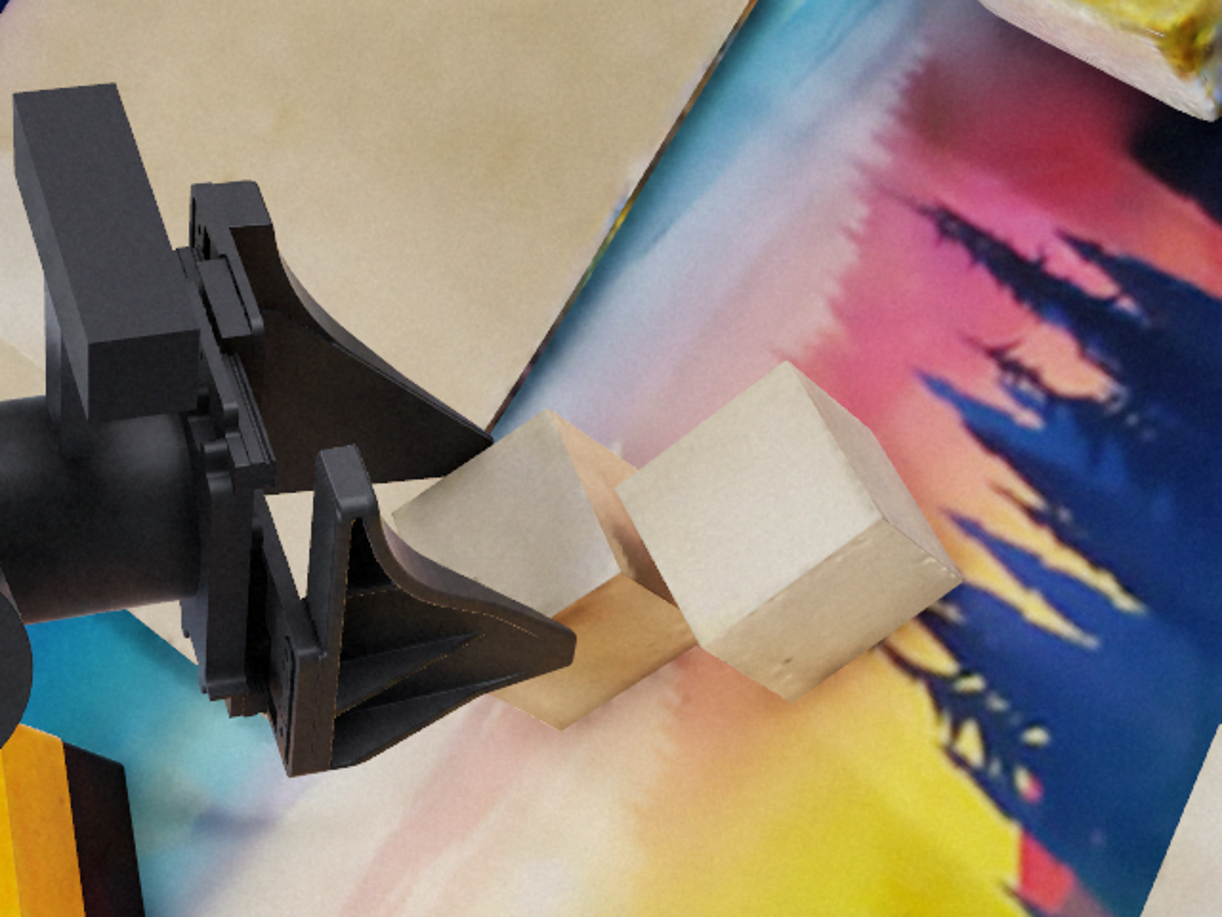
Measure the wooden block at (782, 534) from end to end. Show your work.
Physical span: about 8.0 cm
Edge pixels: (702, 422), (866, 651)
Span in the image = sqrt((866 - 702)^2 + (651 - 422)^2) = 282 px
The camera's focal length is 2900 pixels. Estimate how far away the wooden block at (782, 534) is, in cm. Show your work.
Distance from the camera = focal length * physical span / span in the image = 2900 * 8.0 / 282 = 82.3 cm
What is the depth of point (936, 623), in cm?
80.7
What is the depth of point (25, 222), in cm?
101.6
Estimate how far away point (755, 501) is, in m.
0.779
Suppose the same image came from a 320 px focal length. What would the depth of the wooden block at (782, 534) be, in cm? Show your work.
Distance from the camera = focal length * physical span / span in the image = 320 * 8.0 / 282 = 9.1 cm
